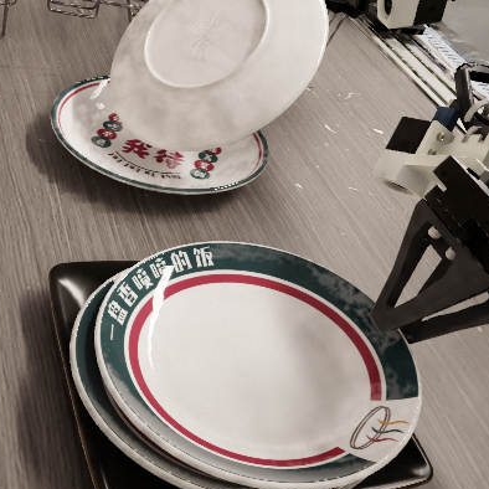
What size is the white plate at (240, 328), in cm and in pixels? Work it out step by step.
True size ≈ 19.9 cm
Edges: (98, 312), (418, 419)
Size in pixels = √((418 − 98)² + (419 − 312)²) = 337 px
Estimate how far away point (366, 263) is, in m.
0.594
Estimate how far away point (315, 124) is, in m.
0.762
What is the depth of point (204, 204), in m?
0.611
